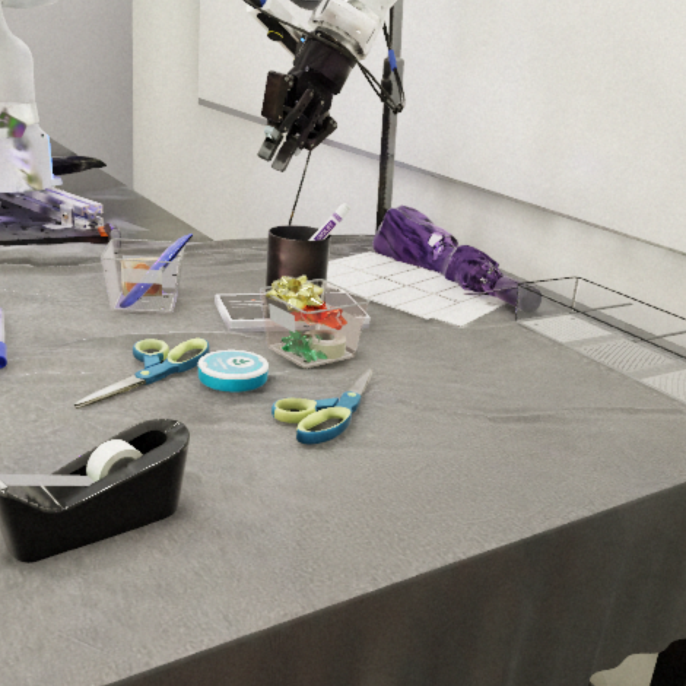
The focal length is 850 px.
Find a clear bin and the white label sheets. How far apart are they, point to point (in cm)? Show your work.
Clear bin: at (124, 278), depth: about 109.8 cm
White label sheets: at (418, 283), depth: about 136.4 cm
Gap in the image plane: about 39.1 cm
Depth gap = 136.4 - 109.8 = 26.6 cm
Straight-line distance = sqrt(gap in the image plane^2 + depth gap^2) = sqrt(39.1^2 + 26.6^2) = 47.3 cm
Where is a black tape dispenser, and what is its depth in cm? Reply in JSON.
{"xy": [73, 502], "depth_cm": 62.9}
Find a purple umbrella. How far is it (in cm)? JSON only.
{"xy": [396, 234], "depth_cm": 146.1}
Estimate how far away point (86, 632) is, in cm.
56.2
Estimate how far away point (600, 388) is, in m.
1.04
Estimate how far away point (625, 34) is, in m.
1.22
